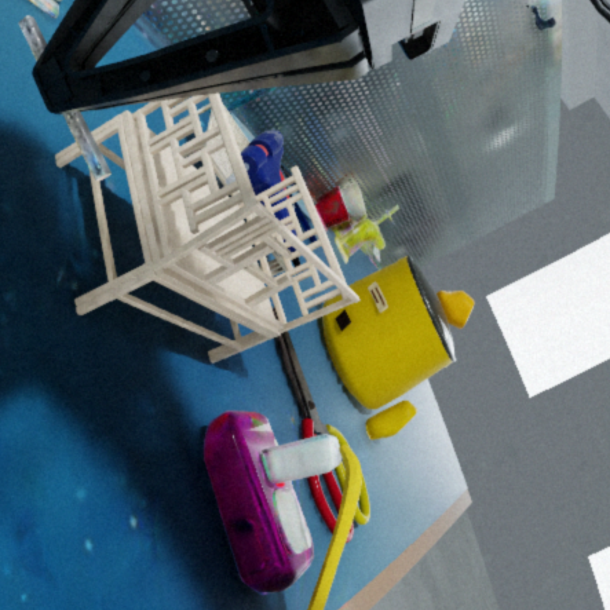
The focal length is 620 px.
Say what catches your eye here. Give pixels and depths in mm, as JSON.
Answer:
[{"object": "yellow appliance", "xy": [394, 357], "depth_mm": 677}]

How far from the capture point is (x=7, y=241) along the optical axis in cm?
24.8

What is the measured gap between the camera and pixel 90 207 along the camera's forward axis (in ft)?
1.087

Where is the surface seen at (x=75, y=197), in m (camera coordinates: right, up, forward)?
(-0.126, 0.058, 0.319)

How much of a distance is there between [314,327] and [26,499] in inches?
20.15

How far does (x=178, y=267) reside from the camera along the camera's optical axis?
27.5 centimetres

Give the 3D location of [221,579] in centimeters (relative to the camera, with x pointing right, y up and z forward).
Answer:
(-4.0, -14.4, 30.0)

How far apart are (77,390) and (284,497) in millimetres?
142

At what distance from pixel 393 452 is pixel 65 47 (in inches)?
29.56

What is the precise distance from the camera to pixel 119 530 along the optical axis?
0.243 m

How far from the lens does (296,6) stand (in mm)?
125

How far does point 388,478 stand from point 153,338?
0.476 m

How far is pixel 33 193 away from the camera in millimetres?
282

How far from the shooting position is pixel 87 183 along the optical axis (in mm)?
339

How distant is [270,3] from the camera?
0.364ft
